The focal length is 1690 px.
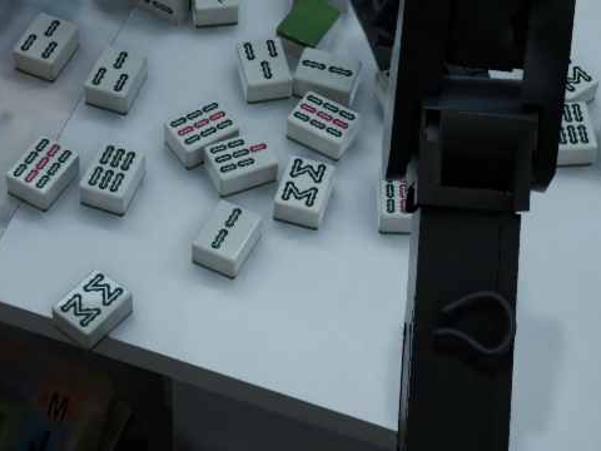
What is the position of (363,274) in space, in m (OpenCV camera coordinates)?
(0.043, 0.033, 1.138)

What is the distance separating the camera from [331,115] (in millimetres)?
1192

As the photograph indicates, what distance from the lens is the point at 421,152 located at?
32.85 inches

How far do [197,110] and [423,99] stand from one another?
374 mm

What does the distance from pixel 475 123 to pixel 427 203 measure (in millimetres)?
47

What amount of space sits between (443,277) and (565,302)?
0.315m

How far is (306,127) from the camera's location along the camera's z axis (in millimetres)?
1185

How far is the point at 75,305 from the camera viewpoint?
1.084 m

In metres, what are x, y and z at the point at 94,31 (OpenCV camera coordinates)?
(-0.154, -0.145, 1.260)

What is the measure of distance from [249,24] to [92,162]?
190mm

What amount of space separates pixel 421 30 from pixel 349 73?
39.8 cm

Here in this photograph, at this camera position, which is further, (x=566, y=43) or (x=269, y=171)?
(x=269, y=171)

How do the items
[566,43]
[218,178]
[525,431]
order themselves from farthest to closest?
[218,178], [525,431], [566,43]

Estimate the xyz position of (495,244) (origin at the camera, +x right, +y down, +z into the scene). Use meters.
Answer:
(0.097, 0.010, 0.839)

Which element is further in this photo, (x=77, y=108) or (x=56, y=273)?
(x=77, y=108)

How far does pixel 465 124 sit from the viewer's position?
0.837m

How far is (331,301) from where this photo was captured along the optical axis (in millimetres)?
1123

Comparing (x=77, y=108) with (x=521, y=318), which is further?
(x=77, y=108)

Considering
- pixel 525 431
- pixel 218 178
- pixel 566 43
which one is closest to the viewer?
pixel 566 43

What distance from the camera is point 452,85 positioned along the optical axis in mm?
847

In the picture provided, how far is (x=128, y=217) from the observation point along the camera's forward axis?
115.7 cm

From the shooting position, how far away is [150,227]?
1153mm

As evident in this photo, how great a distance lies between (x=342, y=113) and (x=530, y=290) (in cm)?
18.4
